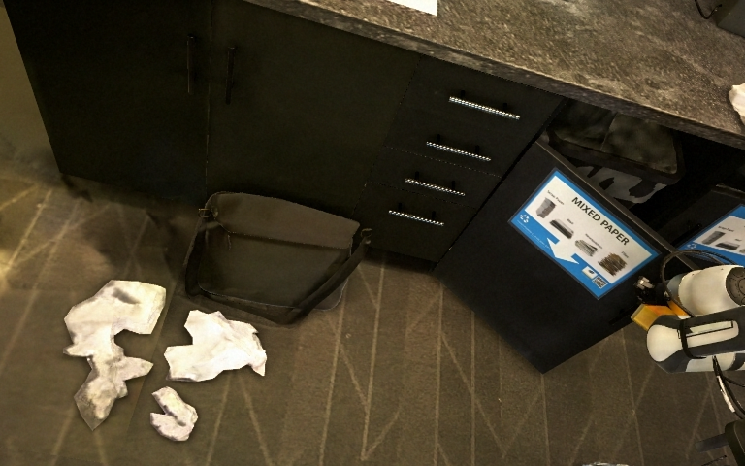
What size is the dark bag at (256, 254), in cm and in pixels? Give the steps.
Real span ≈ 41.9 cm
Opposite edges: (196, 237), (347, 282)
Span in pixels = √((347 - 196)² + (282 - 237)²) = 158 px
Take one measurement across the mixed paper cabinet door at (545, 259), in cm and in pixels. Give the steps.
Real span ≈ 45.5 cm
Opposite edges: (482, 207), (626, 325)
Span in pixels = √((626 - 482)² + (325 - 207)²) = 186 px
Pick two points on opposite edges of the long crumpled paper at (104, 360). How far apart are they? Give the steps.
Real span ≈ 37.5 cm
Opposite edges: (91, 429), (120, 280)
Span in pixels = √((120 - 91)² + (429 - 280)²) = 152 px
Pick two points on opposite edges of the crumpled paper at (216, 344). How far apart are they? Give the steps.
Real span ≈ 23.8 cm
Opposite edges: (167, 346), (260, 343)
Span in pixels = √((260 - 167)² + (346 - 343)²) = 93 px
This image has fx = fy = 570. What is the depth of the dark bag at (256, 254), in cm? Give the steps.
Distance = focal length · real span / span in pixels = 570 · 41.9 / 158 = 151.2 cm
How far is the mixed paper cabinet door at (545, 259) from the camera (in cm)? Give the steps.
Distance = focal length · real span / span in pixels = 570 · 45.5 / 186 = 139.4 cm
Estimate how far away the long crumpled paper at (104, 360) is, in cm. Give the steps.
Distance = focal length · real span / span in pixels = 570 · 37.5 / 152 = 140.6 cm
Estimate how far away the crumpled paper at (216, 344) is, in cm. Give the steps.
Distance = focal length · real span / span in pixels = 570 · 23.8 / 93 = 145.9 cm
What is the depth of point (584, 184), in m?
1.230
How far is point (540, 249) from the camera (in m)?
1.418
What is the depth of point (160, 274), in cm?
158.3
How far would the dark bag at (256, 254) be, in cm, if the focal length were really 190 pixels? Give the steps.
Distance = focal length · real span / span in pixels = 190 · 41.9 / 158 = 50.4 cm
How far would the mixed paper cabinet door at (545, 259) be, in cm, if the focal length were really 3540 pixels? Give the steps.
Distance = focal length · real span / span in pixels = 3540 · 45.5 / 186 = 866.0 cm
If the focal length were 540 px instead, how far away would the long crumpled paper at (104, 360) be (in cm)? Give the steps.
Distance = focal length · real span / span in pixels = 540 · 37.5 / 152 = 133.2 cm
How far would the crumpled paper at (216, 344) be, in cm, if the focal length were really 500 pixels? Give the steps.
Distance = focal length · real span / span in pixels = 500 · 23.8 / 93 = 128.0 cm
